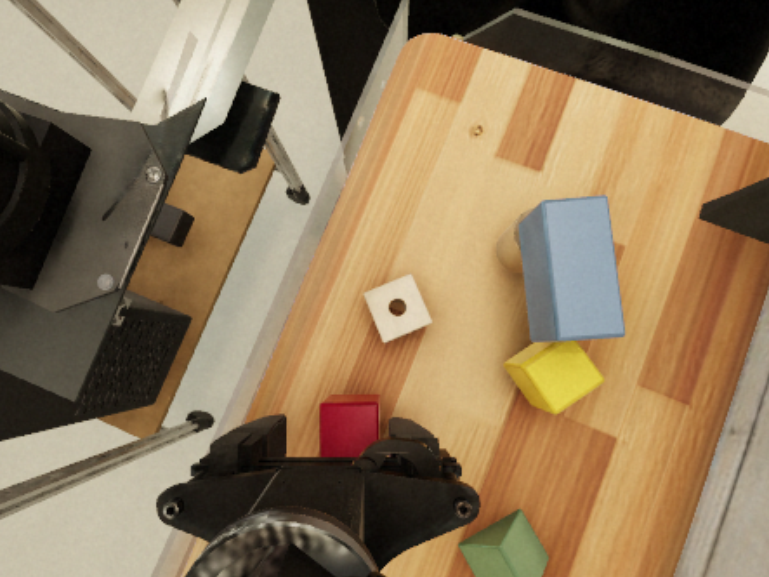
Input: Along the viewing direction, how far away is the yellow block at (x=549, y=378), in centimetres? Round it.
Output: 16 centimetres
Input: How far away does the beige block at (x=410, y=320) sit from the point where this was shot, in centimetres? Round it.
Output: 19 centimetres
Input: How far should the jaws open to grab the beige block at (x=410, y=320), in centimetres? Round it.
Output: 3 centimetres
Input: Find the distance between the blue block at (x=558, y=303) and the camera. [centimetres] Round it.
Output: 14 centimetres
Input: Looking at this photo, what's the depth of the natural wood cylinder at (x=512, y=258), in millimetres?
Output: 182 millimetres
